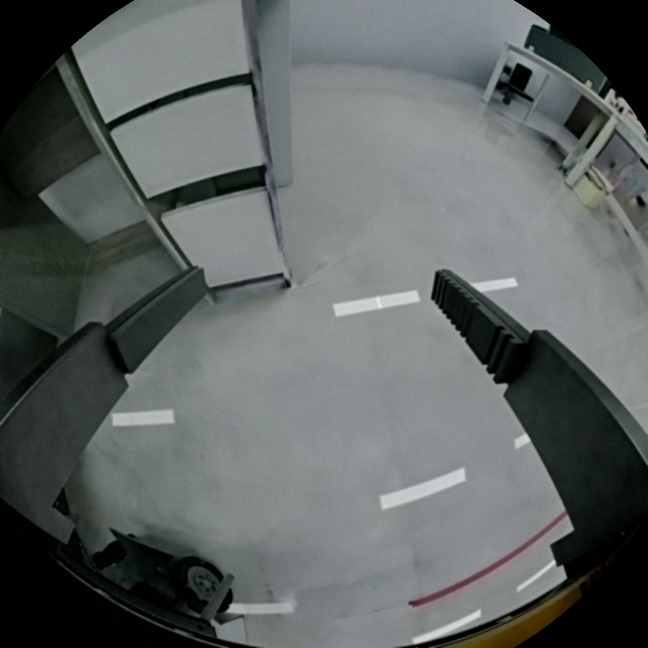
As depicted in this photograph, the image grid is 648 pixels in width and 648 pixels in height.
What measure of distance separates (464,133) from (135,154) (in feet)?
5.736

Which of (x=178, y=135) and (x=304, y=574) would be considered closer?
(x=178, y=135)

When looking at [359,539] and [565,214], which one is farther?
[565,214]

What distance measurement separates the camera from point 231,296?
27.44 inches

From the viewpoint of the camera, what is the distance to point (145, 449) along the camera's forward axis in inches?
21.03

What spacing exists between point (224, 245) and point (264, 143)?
0.244m

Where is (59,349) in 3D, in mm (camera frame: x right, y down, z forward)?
(-56, 5, 34)

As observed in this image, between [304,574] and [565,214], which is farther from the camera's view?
[565,214]

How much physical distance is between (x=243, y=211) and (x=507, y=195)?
4.113ft

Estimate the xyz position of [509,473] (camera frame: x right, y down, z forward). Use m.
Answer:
(0.544, 0.440, 0.533)

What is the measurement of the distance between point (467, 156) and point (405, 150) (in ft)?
1.292

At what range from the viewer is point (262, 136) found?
0.928 ft

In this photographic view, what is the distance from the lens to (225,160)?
11.99 inches

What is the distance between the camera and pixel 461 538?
470 millimetres

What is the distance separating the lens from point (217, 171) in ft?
1.046

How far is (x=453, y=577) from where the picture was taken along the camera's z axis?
0.420 meters

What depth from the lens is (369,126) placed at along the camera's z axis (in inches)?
41.81

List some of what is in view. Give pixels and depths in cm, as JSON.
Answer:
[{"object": "white desk drawer", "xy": [210, 56], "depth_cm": 15.4}]
